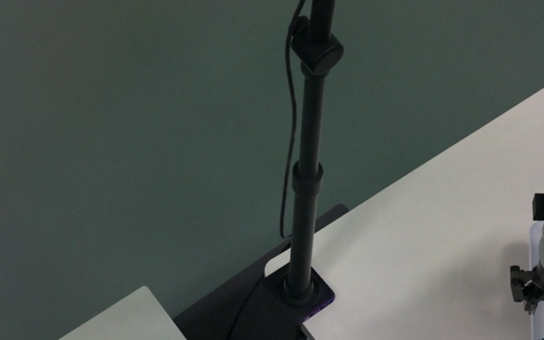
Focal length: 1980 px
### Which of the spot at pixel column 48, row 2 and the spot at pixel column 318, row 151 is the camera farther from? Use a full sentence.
For the spot at pixel column 48, row 2 versus the spot at pixel column 318, row 151, the deeper object is the spot at pixel column 48, row 2.

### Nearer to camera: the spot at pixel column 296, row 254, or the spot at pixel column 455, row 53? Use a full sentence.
From the camera's viewpoint, the closer of the spot at pixel column 296, row 254 and the spot at pixel column 455, row 53 is the spot at pixel column 296, row 254.

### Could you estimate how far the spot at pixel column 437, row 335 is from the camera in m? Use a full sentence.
The depth at the spot at pixel column 437, row 335 is 2.52 metres.

